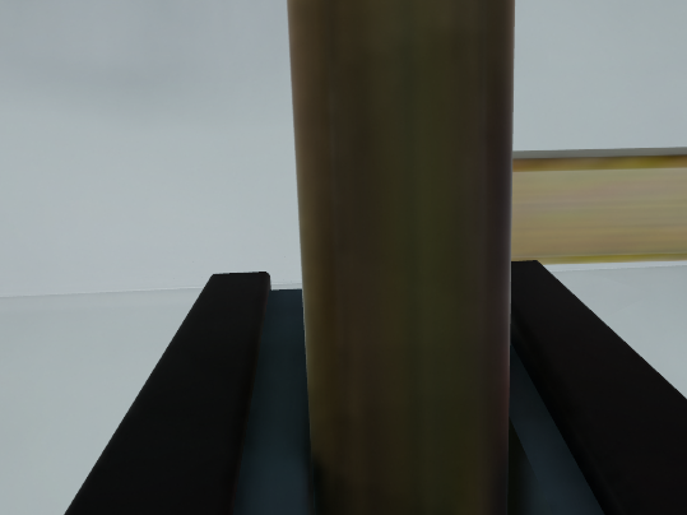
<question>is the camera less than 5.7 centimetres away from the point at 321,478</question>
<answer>Yes</answer>
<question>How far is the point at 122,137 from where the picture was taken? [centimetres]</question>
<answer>37.5 centimetres or so.</answer>
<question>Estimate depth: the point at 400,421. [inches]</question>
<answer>1.6 inches or so.</answer>
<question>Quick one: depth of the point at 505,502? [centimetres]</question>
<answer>The depth is 4.3 centimetres.</answer>
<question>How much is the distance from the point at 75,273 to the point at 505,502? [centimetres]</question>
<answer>That's roughly 46.2 centimetres.</answer>
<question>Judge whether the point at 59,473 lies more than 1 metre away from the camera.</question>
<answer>No</answer>
